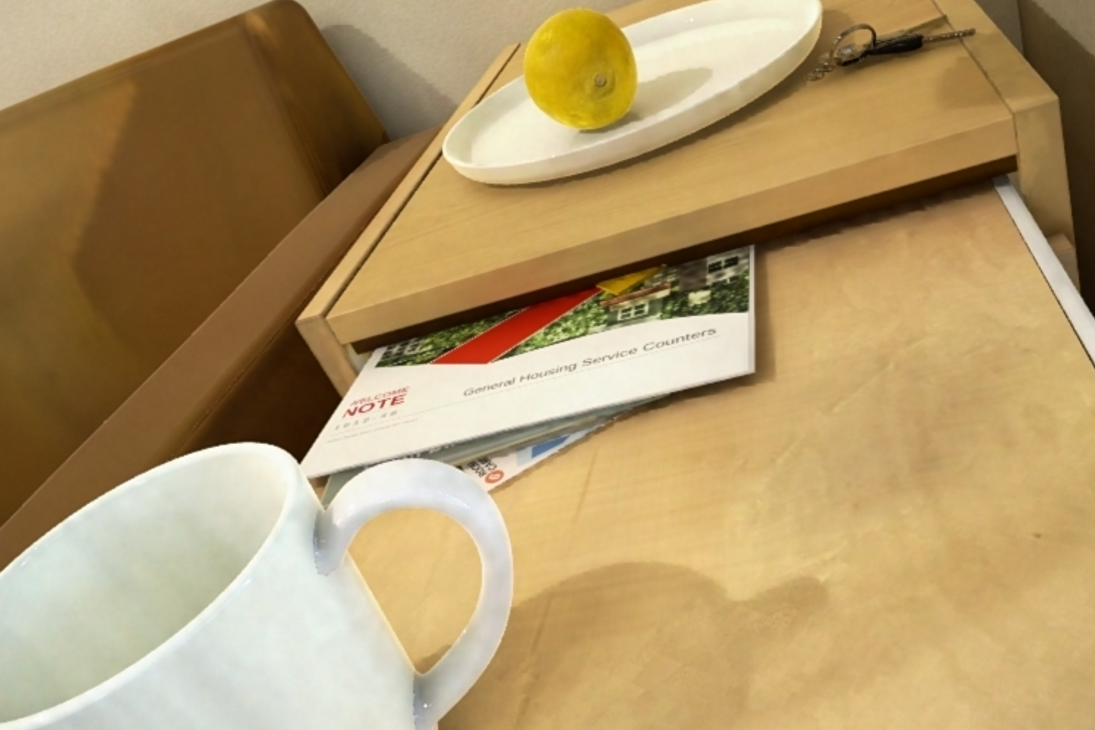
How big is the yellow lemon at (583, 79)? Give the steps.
Actual size ≈ 7.0 cm
Edge pixels: (560, 12), (599, 127)
Size in pixels = sqrt((599 - 560)^2 + (127 - 12)^2) = 121 px
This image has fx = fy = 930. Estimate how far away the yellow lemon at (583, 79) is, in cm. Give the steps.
Distance = focal length * actual size / size in pixels = 930 * 7.0 / 121 = 53.8 cm
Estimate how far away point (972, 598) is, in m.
0.25
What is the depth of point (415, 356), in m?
0.49
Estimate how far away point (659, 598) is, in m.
0.29
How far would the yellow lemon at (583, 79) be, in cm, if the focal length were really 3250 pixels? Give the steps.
Distance = focal length * actual size / size in pixels = 3250 * 7.0 / 121 = 188.0 cm
